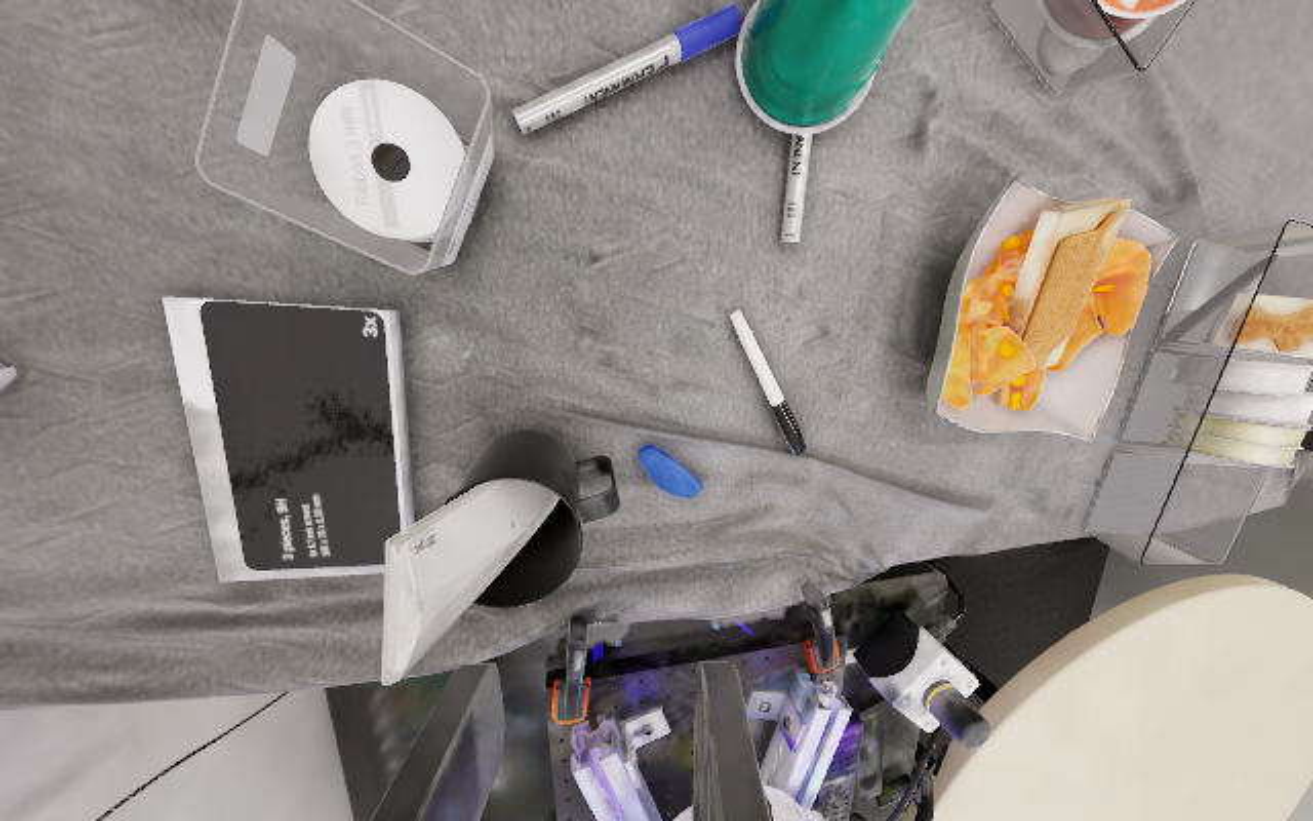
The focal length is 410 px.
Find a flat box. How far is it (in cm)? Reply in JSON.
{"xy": [290, 427], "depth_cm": 27.1}
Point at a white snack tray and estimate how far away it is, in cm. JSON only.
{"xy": [1071, 399], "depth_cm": 37.2}
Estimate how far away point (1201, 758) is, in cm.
67.0
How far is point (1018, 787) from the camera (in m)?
0.586
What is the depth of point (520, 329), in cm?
30.1
